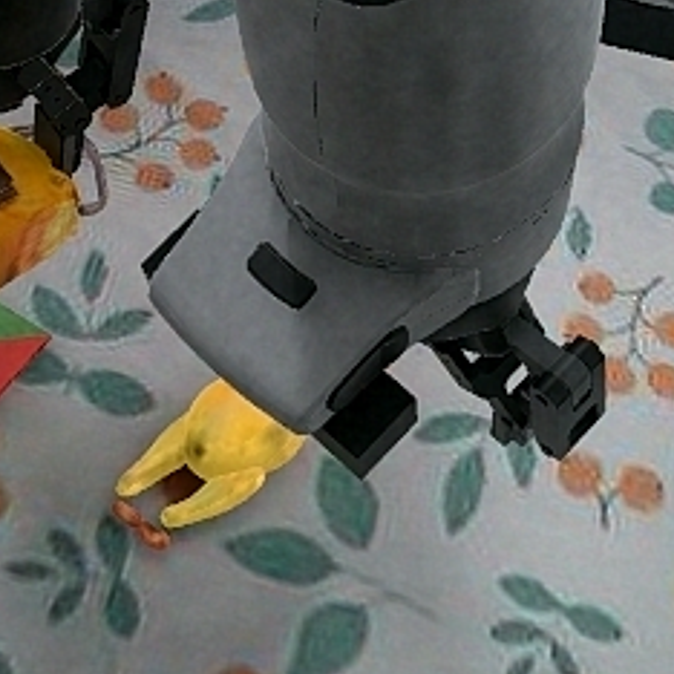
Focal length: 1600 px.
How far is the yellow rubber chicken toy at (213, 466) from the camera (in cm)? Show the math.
True size ≈ 4.6 cm
Endpoints: (170, 423), (244, 498)
Size in the image = √((244 - 170)² + (498 - 423)²) = 105 px
Distance = focal length × true size / size in the image = 1600 × 4.6 / 105 = 70.1 cm
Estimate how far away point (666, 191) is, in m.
0.845
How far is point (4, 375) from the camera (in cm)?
72.0
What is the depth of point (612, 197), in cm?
83.8
